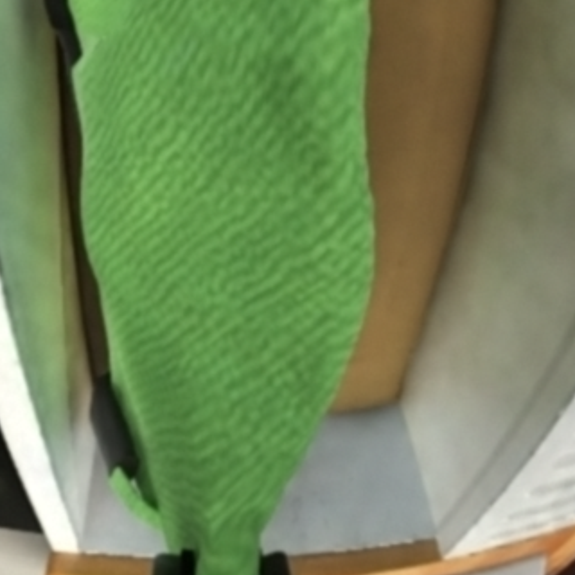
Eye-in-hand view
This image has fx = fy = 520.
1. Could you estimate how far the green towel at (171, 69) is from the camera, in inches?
2.4 in
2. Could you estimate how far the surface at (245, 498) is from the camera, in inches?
2.9 in
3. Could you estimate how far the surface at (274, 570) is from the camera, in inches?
3.1 in
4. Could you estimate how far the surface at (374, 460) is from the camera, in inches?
9.3 in
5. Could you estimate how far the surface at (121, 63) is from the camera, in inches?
2.6 in
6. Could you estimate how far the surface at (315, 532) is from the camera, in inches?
8.0 in
